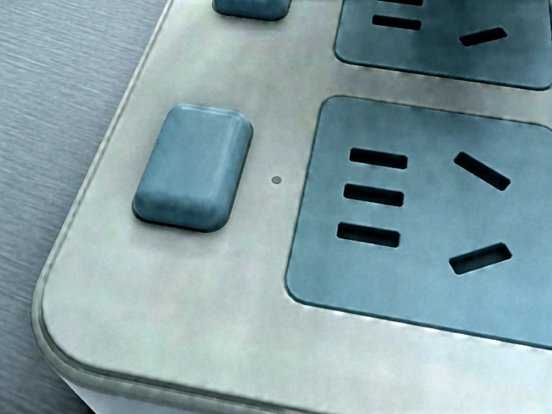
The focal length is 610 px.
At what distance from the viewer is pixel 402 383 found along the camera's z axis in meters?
0.067

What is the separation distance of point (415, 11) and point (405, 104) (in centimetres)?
2.1

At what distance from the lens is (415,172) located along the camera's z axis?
3.29 inches

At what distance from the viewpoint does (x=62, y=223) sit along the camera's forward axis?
4.56 inches

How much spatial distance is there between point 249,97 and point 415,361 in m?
0.045

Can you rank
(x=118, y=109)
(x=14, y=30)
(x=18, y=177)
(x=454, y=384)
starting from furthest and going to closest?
(x=14, y=30) > (x=18, y=177) > (x=118, y=109) > (x=454, y=384)

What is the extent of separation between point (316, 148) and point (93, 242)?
0.033 metres

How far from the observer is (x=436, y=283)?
74 millimetres

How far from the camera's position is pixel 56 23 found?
14.8 cm

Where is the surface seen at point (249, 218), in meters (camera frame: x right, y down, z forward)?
(-0.004, 0.002, 0.079)

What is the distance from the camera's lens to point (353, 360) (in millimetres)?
69

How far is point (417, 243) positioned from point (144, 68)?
0.050m

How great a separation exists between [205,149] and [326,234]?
0.78 inches

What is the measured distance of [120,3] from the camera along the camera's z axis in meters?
0.152

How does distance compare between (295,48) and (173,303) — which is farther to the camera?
(295,48)

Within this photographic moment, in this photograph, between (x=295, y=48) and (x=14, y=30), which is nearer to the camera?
(x=295, y=48)

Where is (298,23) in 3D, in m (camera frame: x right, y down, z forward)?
(0.004, -0.031, 0.101)

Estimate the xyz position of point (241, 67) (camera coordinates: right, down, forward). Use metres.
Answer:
(-0.005, -0.022, 0.095)

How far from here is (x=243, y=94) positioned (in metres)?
0.092

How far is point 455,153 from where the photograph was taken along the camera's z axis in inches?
3.36

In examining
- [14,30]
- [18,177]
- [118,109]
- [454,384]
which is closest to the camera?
[454,384]

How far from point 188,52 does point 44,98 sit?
5.2 centimetres
